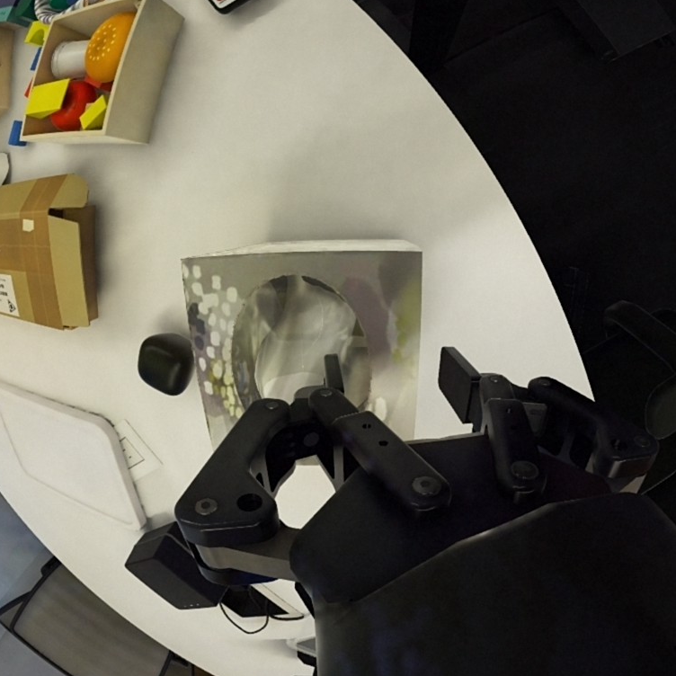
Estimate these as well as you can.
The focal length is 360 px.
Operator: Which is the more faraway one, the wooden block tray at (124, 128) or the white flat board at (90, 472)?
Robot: The white flat board
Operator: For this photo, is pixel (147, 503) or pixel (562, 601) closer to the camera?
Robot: Pixel (562, 601)
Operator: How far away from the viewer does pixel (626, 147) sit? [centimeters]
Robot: 75.9 cm
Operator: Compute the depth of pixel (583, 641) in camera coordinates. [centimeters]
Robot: 2.0 cm
